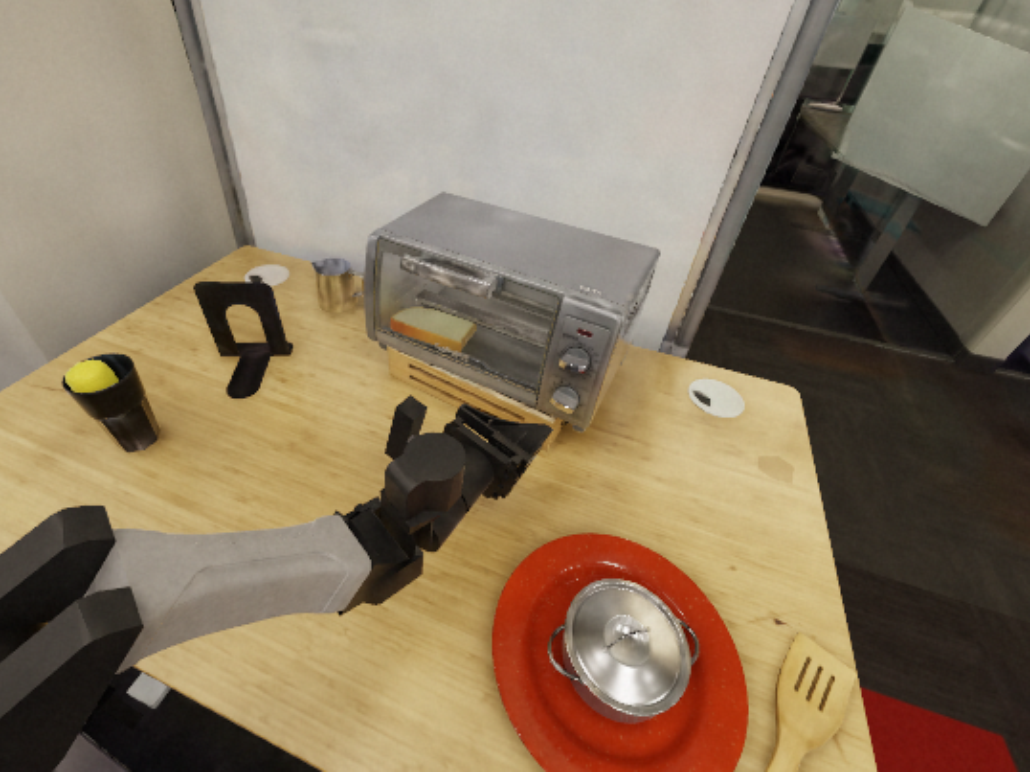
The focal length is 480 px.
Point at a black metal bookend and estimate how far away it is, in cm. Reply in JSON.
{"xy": [249, 384], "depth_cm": 78.6}
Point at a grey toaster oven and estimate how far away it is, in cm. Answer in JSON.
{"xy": [452, 255], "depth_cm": 65.4}
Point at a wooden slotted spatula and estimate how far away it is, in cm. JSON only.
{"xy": [808, 721], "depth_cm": 46.9}
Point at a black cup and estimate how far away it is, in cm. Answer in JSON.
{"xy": [113, 412], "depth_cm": 61.3}
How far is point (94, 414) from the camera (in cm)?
60.8
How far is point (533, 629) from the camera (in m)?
0.52
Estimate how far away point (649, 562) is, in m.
0.57
